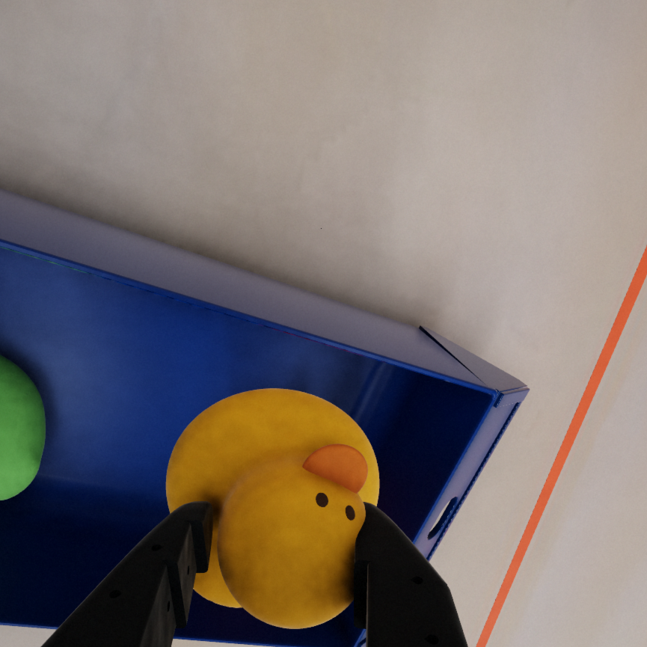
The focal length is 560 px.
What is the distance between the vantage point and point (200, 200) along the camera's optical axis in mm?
160

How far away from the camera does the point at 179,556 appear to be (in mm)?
85

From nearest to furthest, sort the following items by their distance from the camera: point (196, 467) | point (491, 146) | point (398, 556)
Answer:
point (398, 556), point (196, 467), point (491, 146)

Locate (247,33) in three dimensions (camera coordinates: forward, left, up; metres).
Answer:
(0.148, 0.020, 0.076)

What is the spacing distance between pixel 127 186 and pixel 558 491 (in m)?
0.21

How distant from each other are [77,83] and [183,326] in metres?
0.07

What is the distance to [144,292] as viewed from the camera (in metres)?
0.16

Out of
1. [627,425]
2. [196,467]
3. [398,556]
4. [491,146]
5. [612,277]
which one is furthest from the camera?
[627,425]

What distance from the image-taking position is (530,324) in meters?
0.21

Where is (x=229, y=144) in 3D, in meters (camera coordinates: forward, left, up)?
(0.157, 0.026, 0.050)

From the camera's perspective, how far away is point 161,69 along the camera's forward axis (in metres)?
0.14

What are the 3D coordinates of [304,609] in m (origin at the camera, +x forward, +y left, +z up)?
(0.086, 0.003, -0.044)

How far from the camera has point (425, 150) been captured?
173 millimetres

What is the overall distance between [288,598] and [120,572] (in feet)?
0.08

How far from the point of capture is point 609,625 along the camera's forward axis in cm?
29.9

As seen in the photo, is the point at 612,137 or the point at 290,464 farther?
the point at 612,137

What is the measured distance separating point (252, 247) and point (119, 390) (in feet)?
0.20

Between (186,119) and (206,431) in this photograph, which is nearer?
(206,431)

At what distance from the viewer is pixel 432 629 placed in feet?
0.24

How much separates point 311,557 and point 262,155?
0.11 m

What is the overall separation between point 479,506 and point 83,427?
6.38 inches

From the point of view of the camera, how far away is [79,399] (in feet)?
0.56

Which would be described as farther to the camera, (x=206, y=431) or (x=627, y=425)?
(x=627, y=425)
